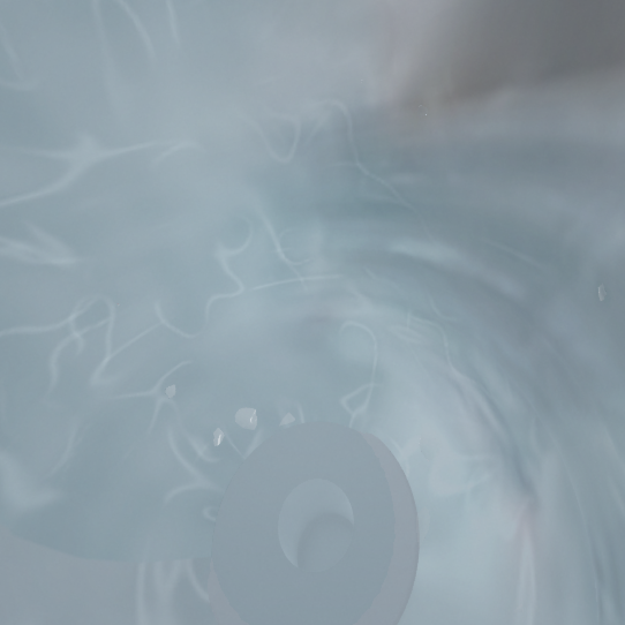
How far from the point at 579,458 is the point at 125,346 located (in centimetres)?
24.0

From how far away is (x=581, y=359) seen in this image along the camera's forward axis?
0.094 metres

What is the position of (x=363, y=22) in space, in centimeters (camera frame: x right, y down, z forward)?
(2.3, -13.6, 12.4)

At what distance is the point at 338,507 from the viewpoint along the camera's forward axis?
0.866 feet

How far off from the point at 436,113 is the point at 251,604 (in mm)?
277

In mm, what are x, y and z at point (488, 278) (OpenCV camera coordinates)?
(82, -17, 136)

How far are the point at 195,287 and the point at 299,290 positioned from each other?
0.082 m

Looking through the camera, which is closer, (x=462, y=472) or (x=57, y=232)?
(x=57, y=232)

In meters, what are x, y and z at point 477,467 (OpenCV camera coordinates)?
(0.090, 0.083, 0.168)

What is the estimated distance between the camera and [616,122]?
6.7 cm

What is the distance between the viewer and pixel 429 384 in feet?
0.682

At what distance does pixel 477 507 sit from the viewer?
16.1 cm

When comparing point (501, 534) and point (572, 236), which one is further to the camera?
point (501, 534)

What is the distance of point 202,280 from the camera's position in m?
0.219

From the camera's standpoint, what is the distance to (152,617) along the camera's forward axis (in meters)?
0.159

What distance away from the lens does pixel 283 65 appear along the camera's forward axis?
0.153m

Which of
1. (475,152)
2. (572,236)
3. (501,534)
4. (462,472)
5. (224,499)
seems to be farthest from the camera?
(224,499)

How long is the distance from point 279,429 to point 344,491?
6.8 centimetres

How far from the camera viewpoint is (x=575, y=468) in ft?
0.337

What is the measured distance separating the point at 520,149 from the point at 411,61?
0.065 m

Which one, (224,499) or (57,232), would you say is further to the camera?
(224,499)

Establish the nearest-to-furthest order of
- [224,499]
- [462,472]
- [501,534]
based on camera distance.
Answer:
[501,534] < [462,472] < [224,499]

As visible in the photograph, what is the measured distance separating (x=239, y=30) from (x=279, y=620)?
33.1 cm
